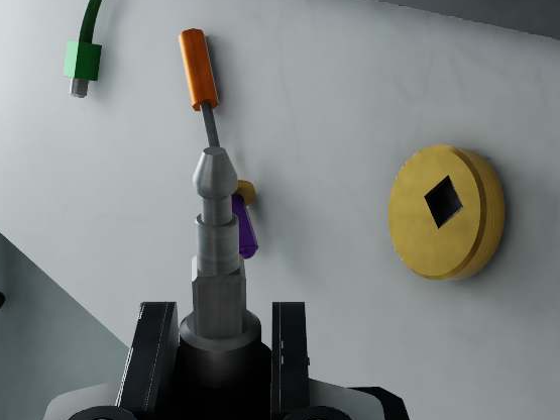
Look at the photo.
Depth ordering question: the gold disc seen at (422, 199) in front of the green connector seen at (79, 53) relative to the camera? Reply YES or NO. YES.
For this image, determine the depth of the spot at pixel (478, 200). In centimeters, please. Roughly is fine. Roughly 31 centimeters.
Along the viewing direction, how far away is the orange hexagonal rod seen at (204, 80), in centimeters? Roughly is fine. Roughly 46 centimeters.
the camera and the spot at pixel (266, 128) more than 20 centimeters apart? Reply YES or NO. YES.
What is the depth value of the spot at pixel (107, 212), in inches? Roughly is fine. Roughly 22 inches.
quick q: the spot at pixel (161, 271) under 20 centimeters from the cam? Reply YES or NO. NO.
